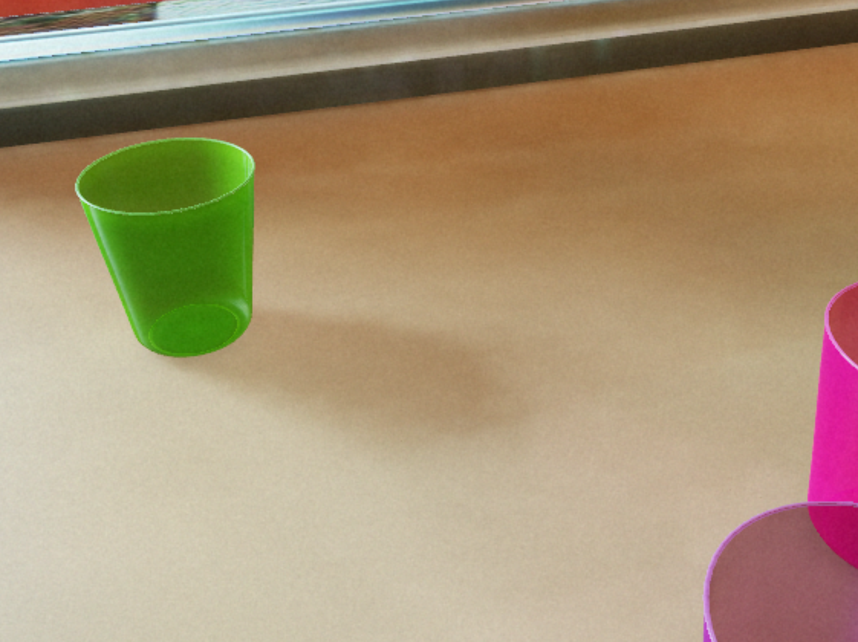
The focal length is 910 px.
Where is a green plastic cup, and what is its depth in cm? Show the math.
Position in the image: (158, 205)
Endpoints: (165, 139), (165, 355)
Span in the image = 355 − 139 = 216 px
True span ≈ 10.4 cm
Depth = focal length × true span ÷ span in the image = 910 × 10.4 ÷ 216 = 43.8 cm
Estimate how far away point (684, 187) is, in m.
0.56
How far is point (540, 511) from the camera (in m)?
0.34
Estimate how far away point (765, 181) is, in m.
0.56
